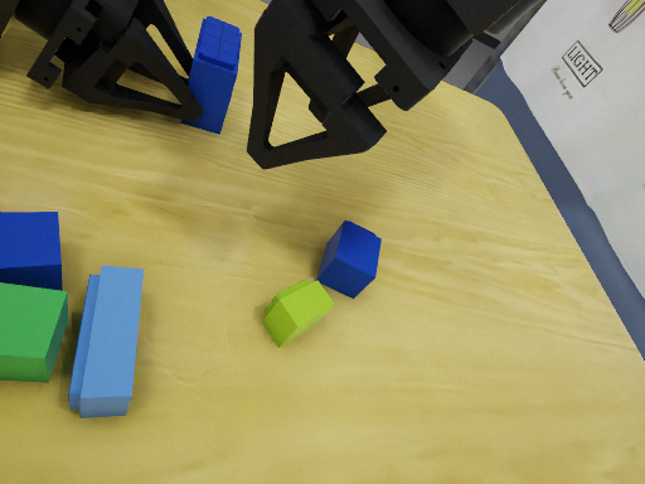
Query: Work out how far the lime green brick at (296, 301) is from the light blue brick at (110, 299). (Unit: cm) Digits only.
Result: 9.7
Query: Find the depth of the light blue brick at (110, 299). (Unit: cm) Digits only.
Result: 19.4
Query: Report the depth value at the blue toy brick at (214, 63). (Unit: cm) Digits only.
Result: 29.4
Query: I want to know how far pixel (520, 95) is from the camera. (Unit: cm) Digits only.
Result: 74.7
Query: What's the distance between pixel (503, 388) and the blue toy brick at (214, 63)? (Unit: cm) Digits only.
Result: 32.6
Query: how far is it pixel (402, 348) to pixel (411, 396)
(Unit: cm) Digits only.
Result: 3.4
